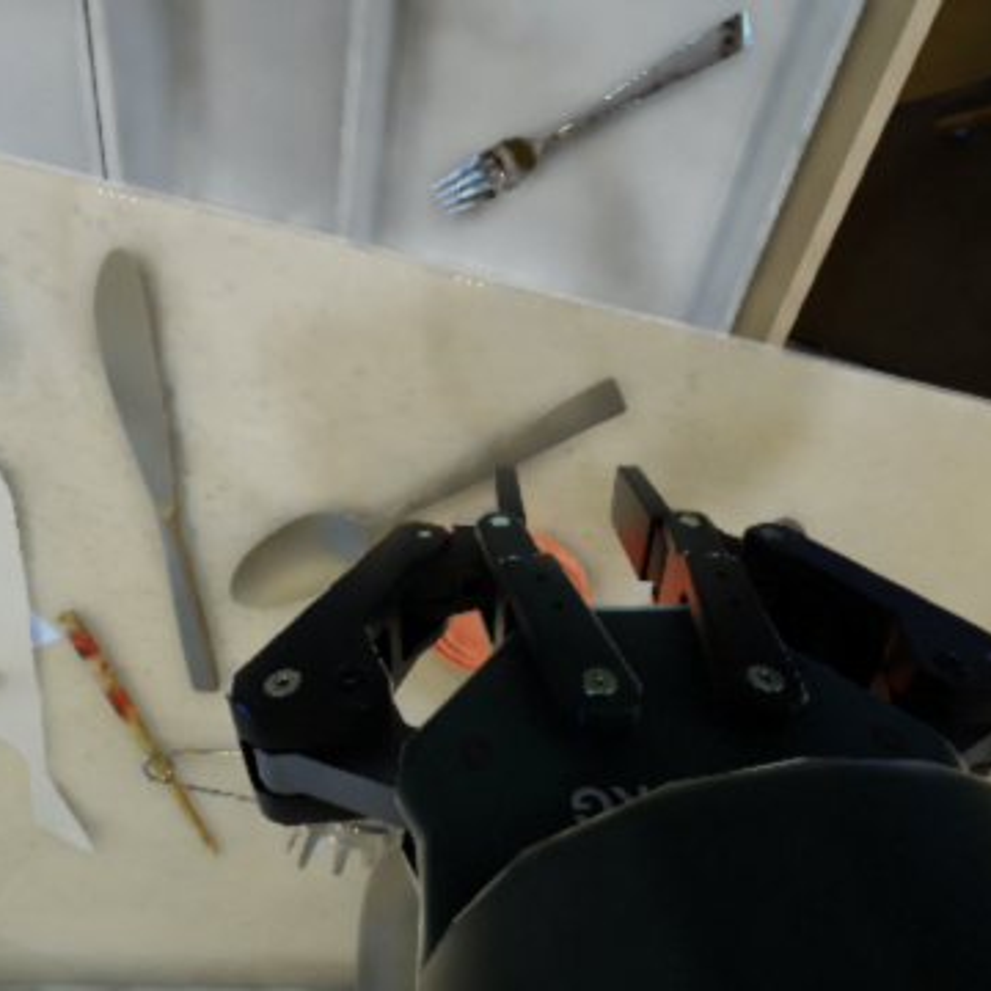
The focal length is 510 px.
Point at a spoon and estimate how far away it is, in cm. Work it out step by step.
Position in the image: (334, 540)
Edge pixels: (228, 594), (621, 398)
Size in pixels = √((621 - 228)² + (594 - 398)²) = 439 px
Physical size ≈ 20.4 cm
Distance = focal length × physical size / size in pixels = 510 × 20.4 / 439 = 23.7 cm
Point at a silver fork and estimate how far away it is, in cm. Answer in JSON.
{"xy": [521, 155], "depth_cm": 31.1}
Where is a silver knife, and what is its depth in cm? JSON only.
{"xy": [114, 276], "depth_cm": 18.7}
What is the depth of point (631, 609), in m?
0.102
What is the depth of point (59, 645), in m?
0.270
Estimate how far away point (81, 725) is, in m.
0.298
